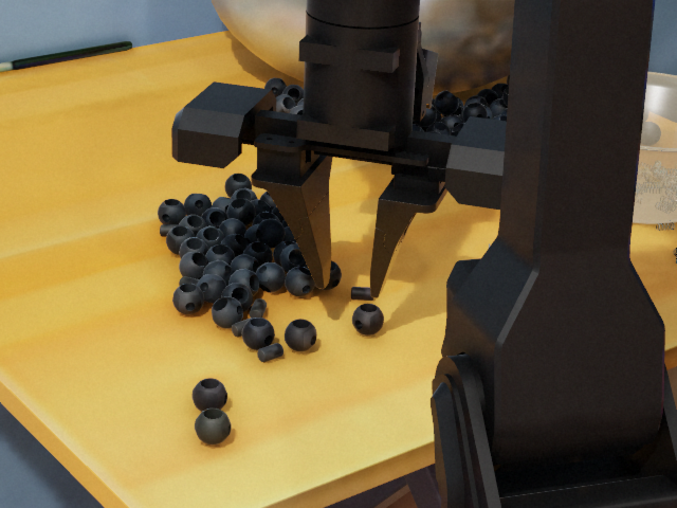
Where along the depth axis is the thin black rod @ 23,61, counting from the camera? 122.8 centimeters.
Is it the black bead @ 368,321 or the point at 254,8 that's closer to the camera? The black bead @ 368,321.
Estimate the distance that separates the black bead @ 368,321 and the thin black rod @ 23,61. 48.6 centimeters.
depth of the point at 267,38 113.8 centimeters.
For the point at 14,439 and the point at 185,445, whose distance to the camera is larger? The point at 14,439.
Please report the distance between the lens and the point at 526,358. 56.6 centimeters.
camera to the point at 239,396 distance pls 81.3 centimeters.
